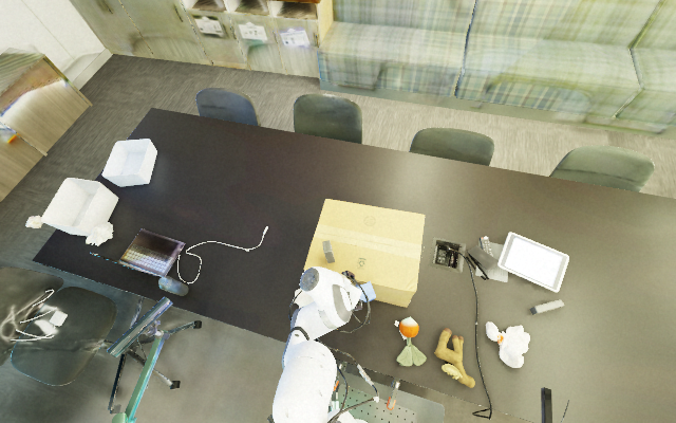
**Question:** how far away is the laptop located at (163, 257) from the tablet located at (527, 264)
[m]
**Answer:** around 1.83 m

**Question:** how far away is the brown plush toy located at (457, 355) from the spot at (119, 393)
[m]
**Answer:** around 2.14 m

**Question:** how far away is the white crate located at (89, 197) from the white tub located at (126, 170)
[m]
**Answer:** around 0.25 m

